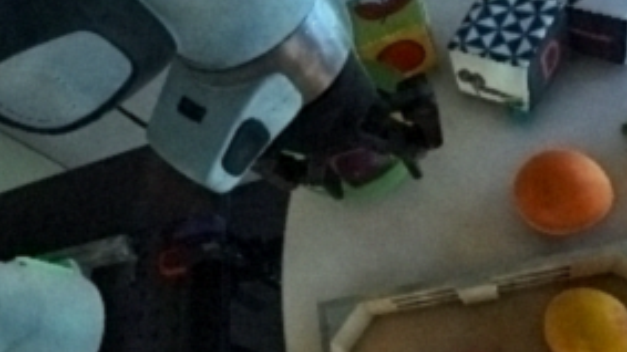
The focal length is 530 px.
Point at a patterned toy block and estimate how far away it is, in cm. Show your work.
Location: (510, 34)
Opposite edges: (465, 20), (558, 72)
Size in pixels = sqrt((558 - 465)^2 + (72 - 20)^2) = 107 px
Actual size ≈ 10.6 cm
Depth = focal length * actual size / size in pixels = 530 * 10.6 / 107 = 52.5 cm
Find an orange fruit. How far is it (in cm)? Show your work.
Location: (550, 189)
Opposite edges: (542, 153), (580, 229)
Size in pixels = sqrt((580 - 542)^2 + (229 - 153)^2) = 85 px
Actual size ≈ 6.8 cm
Depth = focal length * actual size / size in pixels = 530 * 6.8 / 85 = 42.4 cm
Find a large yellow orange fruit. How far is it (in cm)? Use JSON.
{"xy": [599, 319], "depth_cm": 37.8}
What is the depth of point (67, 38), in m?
0.206
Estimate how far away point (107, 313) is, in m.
0.669
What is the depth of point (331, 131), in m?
0.313
